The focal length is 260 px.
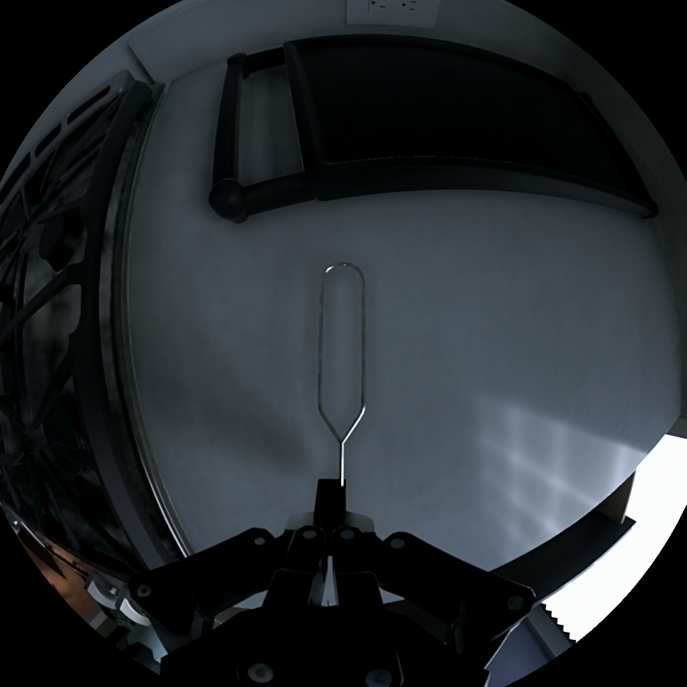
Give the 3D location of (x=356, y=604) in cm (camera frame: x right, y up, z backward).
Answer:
(0.3, -6.9, -4.5)

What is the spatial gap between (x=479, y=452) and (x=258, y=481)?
14.4 cm

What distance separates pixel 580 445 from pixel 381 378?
19.0 centimetres

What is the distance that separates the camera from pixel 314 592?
0.181 ft

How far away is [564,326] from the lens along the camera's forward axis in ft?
0.48

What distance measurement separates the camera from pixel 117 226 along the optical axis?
0.14 m

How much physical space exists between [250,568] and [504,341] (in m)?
0.19

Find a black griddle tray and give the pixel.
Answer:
(480, 138)

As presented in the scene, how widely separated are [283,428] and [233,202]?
0.13 metres

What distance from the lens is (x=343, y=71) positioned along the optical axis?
134 mm

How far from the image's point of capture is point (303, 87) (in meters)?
0.12

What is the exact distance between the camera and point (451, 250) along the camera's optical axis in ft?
0.49

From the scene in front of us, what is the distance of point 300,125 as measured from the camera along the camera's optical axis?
0.395ft

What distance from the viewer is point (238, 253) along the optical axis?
15.1cm

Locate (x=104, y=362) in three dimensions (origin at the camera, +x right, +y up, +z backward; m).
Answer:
(-0.233, -0.019, -0.179)
